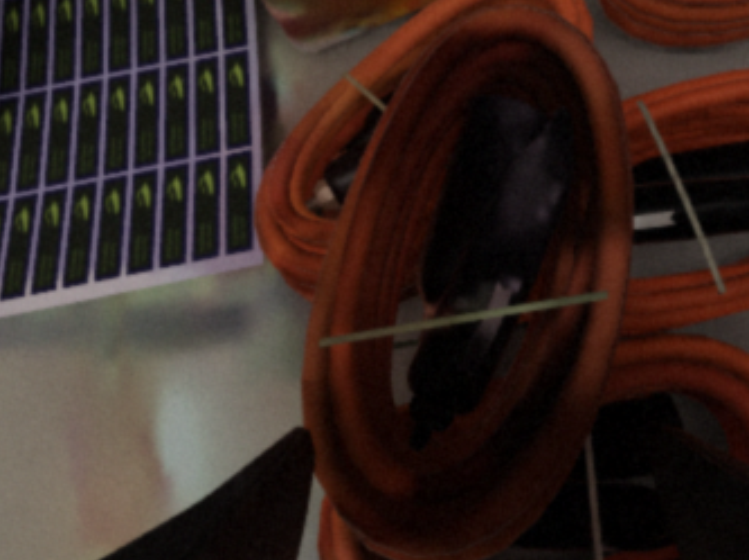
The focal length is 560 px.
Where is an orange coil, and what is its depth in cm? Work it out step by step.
Location: (558, 196)
Edge pixels: (326, 250), (622, 324)
Size in the image = √((622 − 326)² + (324 − 250)²) = 305 px
True size ≈ 7.5 cm
Depth = focal length × true size ÷ size in the image = 560 × 7.5 ÷ 305 = 13.8 cm
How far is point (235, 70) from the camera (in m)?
0.254
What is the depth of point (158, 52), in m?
0.260
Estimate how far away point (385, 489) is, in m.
0.133
